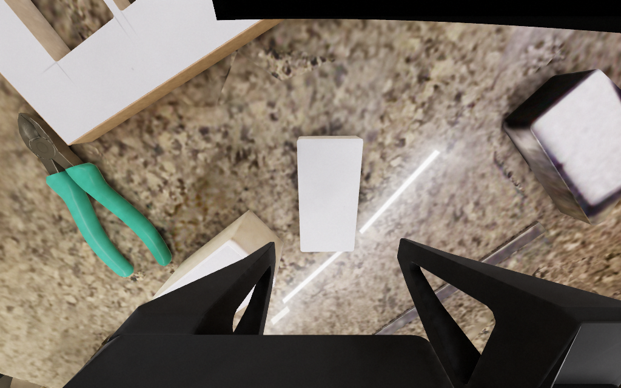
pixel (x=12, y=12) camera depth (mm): 122
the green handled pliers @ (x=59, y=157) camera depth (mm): 161
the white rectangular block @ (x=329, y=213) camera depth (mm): 172
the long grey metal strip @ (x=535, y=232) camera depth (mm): 198
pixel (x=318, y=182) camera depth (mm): 162
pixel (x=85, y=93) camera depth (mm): 138
